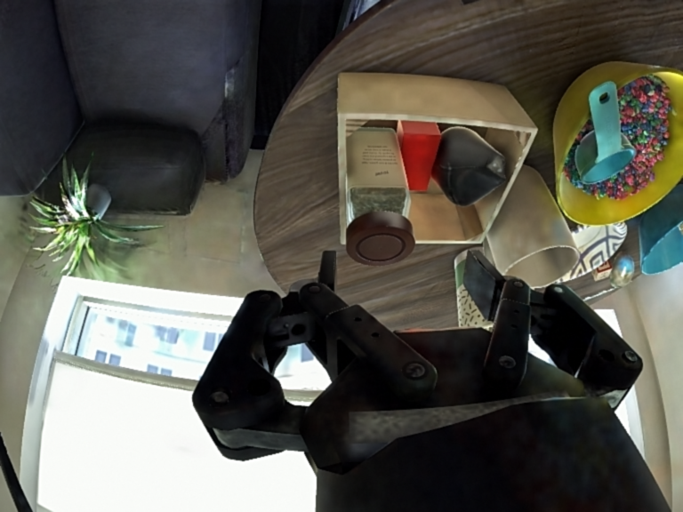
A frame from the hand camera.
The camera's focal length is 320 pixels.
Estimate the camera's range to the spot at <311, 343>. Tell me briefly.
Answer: Roughly 12.4 centimetres from the viewpoint.
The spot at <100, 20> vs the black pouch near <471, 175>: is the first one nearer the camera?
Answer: No.
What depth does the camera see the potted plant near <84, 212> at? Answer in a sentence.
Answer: It's about 68.9 centimetres away.
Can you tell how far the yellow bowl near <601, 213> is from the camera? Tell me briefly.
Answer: Depth: 24.1 centimetres.
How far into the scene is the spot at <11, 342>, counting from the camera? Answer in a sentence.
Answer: The spot at <11, 342> sits about 65.2 centimetres away.
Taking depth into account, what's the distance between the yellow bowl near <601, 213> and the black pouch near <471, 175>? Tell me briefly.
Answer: Best guess: 16.5 centimetres.
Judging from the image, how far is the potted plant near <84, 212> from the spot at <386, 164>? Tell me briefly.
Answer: Somewhere around 89.7 centimetres.
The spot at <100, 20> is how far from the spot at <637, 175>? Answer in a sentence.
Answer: It comes to 117.6 centimetres.
